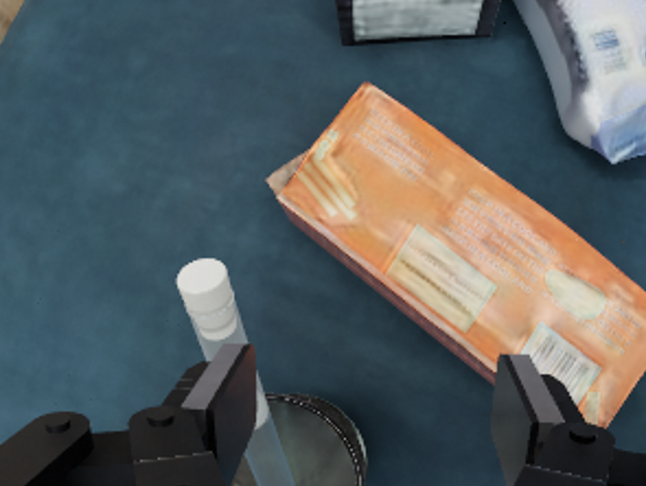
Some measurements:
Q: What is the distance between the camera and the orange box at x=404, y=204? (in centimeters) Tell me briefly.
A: Around 34.7 cm.
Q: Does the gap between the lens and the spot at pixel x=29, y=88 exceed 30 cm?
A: Yes
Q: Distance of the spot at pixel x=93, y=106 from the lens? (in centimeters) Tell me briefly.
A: Somewhere near 43.7 cm.
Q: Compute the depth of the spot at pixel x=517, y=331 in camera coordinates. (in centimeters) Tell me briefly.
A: Estimated at 32.7 cm.
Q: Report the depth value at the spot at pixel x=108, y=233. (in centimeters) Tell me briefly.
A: Roughly 41.6 cm.
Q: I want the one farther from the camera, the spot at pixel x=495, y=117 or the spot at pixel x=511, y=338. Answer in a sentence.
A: It's the spot at pixel x=495, y=117.
